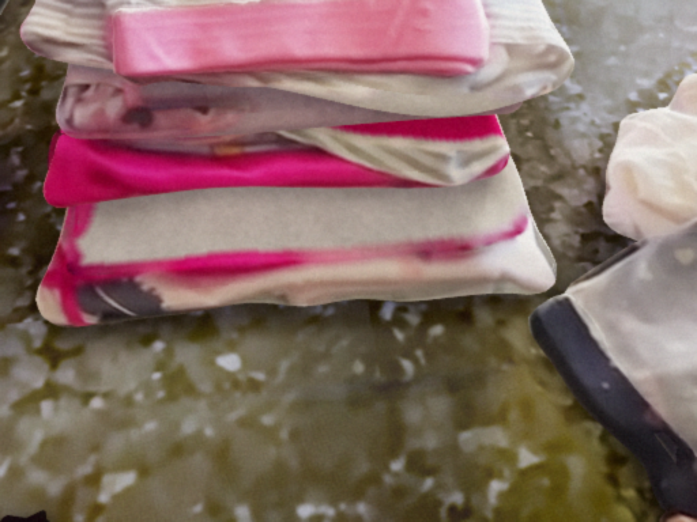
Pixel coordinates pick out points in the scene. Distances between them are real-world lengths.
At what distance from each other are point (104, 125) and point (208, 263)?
72 mm

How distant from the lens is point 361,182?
10.27 inches

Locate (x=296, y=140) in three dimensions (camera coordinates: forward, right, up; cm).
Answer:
(26.0, -2.4, 5.4)

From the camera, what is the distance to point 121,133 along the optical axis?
245 mm

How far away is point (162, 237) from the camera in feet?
0.840

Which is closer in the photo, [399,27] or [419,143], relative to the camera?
[399,27]

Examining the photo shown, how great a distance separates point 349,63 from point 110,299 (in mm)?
139

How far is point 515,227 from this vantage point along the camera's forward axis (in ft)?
0.873

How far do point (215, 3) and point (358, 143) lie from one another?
0.086 m

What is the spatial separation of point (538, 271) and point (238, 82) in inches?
6.05

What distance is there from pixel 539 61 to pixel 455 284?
10.1cm

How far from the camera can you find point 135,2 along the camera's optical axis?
24.6 centimetres

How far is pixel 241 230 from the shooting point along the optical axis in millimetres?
257

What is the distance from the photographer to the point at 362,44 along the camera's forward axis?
0.238 metres

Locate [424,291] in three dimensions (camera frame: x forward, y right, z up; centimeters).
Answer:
(26.1, 3.4, -1.4)

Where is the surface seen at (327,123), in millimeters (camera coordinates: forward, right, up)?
(255, -9, 61)

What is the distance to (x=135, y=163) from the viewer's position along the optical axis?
0.823 feet

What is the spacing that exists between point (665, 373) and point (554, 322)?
0.162ft

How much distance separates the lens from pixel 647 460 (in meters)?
0.243

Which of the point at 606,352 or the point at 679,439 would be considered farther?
the point at 606,352
